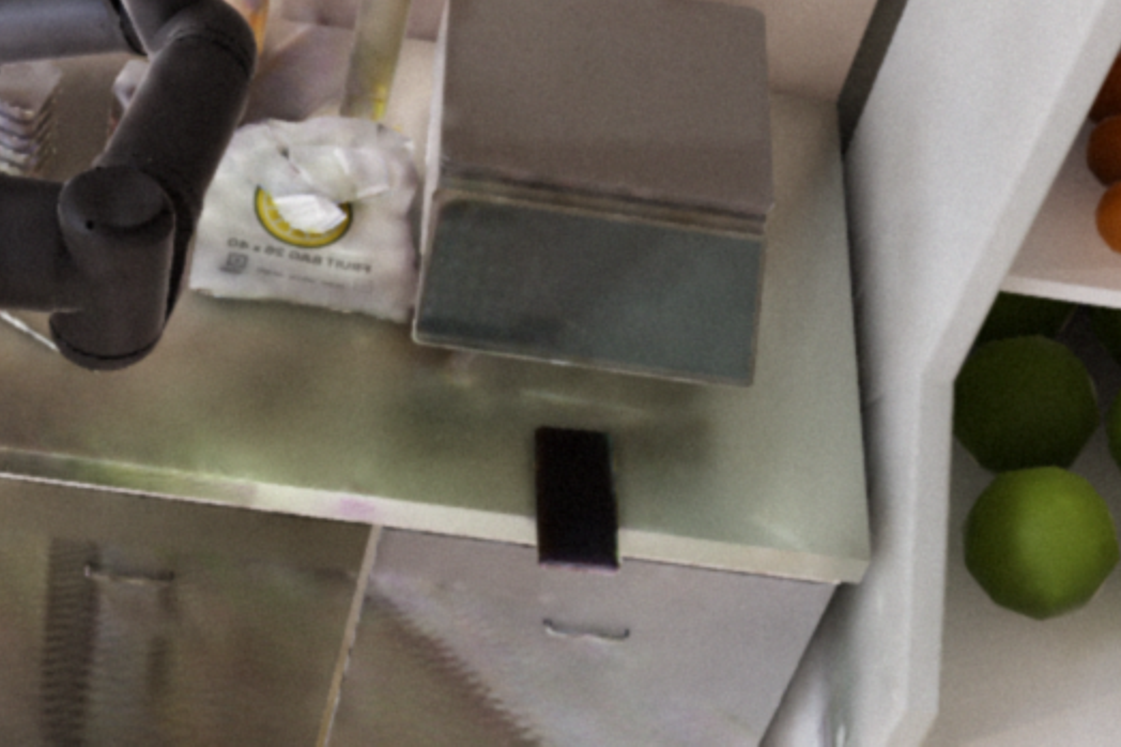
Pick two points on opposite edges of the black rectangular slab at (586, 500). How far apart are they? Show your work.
Actual size ≈ 8.0 cm
Edges: (535, 502), (617, 499)
Size in pixels = √((617 - 535)² + (502 - 499)²) = 82 px
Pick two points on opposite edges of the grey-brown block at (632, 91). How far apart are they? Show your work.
Actual size ≈ 33.3 cm
Edges: (442, 64), (769, 111)
Size in pixels = √((769 - 442)² + (111 - 64)²) = 330 px
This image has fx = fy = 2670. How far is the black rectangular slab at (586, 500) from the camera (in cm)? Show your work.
Distance from the camera = focal length × actual size / size in pixels = 2670 × 8.0 / 82 = 260.5 cm
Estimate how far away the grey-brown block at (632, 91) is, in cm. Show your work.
Distance from the camera = focal length × actual size / size in pixels = 2670 × 33.3 / 330 = 269.4 cm
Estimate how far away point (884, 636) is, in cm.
254.7
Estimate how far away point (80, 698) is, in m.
2.793
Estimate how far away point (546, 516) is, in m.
2.489
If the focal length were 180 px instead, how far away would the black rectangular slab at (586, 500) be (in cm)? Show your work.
Distance from the camera = focal length × actual size / size in pixels = 180 × 8.0 / 82 = 17.6 cm
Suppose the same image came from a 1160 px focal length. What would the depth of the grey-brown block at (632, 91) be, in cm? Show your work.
Distance from the camera = focal length × actual size / size in pixels = 1160 × 33.3 / 330 = 117.1 cm
